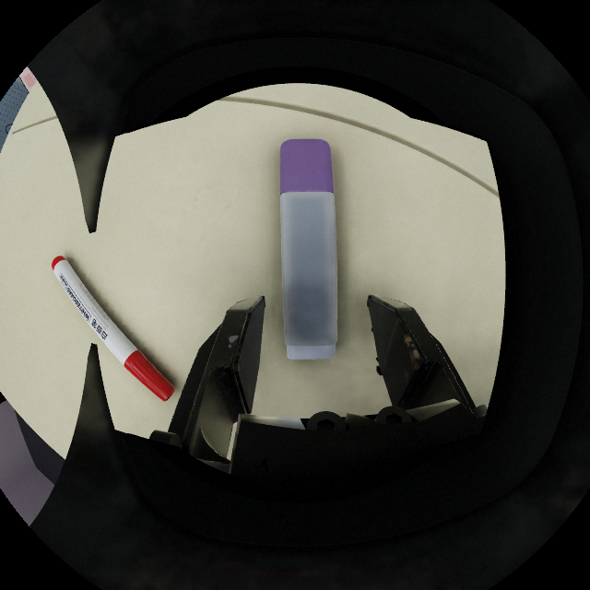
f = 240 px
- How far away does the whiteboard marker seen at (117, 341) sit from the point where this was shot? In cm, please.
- I'd say 12.1 cm.
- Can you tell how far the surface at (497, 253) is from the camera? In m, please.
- It's about 0.126 m away.
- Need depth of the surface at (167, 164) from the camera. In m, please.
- 0.123 m, roughly.
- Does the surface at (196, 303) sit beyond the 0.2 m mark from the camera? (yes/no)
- no
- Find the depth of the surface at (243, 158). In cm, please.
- About 12.3 cm.
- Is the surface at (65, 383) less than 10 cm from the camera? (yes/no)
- no
